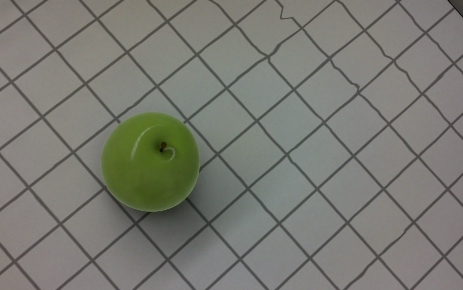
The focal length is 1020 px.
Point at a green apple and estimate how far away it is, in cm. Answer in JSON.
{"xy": [140, 151], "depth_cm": 78.7}
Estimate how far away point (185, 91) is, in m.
0.891
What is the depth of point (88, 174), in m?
0.849
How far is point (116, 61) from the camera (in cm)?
88.3
